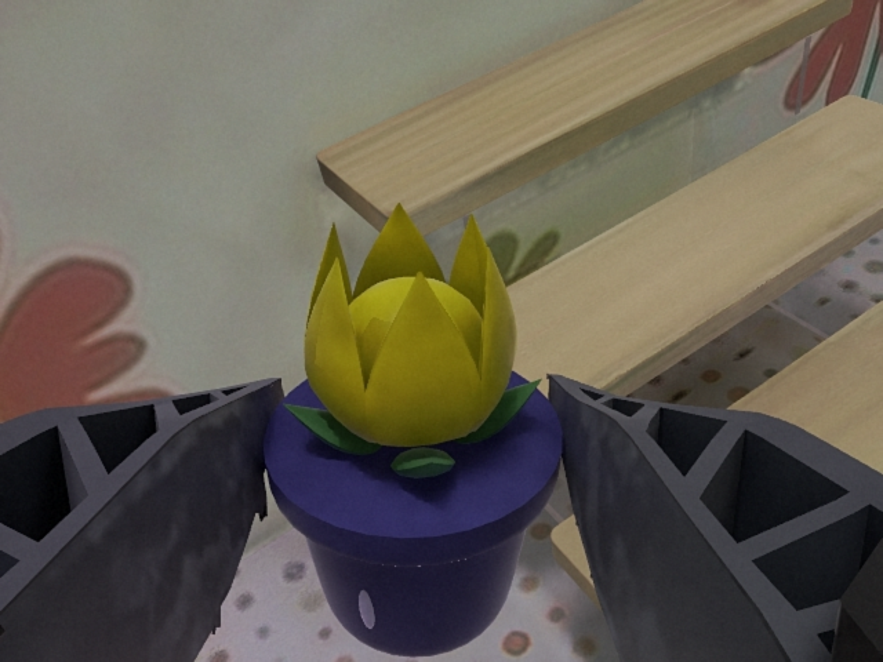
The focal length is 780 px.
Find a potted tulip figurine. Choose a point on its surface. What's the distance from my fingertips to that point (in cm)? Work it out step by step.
Where the fingertips would meet: at (417, 431), depth ≈ 11.8 cm
Potted tulip figurine: at (378, 446), depth ≈ 10.0 cm
Forward = object depth − fingertip depth = 10.0 − 11.8 = -1.8 cm
Right of the fingertips ≈ -0.4 cm
Down from the fingertips ≈ 0.0 cm
Distance = √(forward² + right² + down²) = √((-1.8)² + (-0.4)² + 0.0²) = 1.8 cm
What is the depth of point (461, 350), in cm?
8.5
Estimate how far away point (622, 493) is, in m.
0.074
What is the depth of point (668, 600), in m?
0.061
